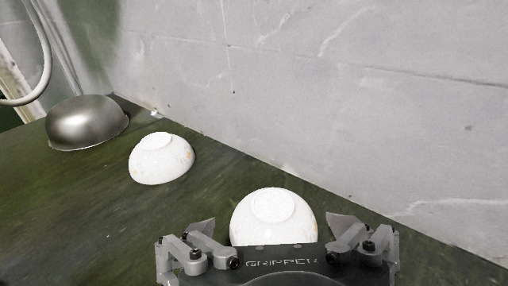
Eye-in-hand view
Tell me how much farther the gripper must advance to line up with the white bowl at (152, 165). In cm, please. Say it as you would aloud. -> Eight centimetres.
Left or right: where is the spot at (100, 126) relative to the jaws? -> Left.
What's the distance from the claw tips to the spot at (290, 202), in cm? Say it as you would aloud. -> Two centimetres.
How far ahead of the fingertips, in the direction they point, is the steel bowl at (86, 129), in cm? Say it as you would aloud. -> Sixteen centimetres.
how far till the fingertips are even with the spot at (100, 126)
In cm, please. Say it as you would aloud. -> Seventeen centimetres.
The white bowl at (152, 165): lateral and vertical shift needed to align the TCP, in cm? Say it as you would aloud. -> Fourteen centimetres left; three centimetres up.
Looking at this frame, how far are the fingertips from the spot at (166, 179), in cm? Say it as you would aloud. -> Fifteen centimetres.
